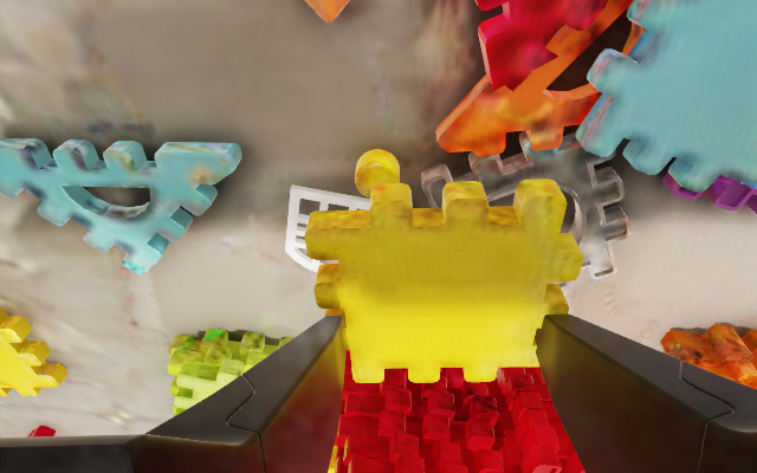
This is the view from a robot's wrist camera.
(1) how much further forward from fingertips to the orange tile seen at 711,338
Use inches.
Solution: around 2 inches
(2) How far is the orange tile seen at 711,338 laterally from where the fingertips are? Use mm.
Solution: 102 millimetres to the right
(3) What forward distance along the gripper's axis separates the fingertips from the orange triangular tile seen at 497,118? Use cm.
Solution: around 2 centimetres
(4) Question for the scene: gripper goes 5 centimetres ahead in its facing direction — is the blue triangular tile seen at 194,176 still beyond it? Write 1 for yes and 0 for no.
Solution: 0
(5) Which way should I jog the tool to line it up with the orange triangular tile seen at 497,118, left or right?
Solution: right
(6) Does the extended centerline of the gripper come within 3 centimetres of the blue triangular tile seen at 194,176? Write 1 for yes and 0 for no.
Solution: 0
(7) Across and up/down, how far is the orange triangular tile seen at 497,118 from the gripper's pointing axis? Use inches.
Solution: 1 inch to the right, 2 inches up
